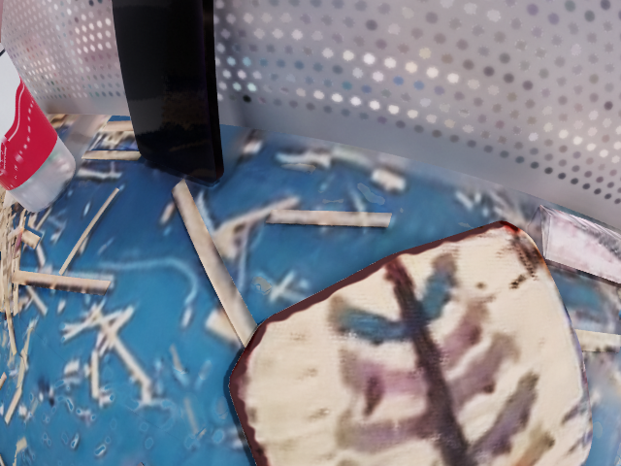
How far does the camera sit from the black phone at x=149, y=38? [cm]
13

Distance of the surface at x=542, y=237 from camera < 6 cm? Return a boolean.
False

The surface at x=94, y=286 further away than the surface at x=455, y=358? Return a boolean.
True

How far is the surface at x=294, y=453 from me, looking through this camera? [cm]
10

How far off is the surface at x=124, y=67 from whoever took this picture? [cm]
15

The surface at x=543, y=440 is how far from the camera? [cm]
9

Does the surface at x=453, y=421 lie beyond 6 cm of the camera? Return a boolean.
True

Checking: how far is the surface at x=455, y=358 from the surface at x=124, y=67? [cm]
24

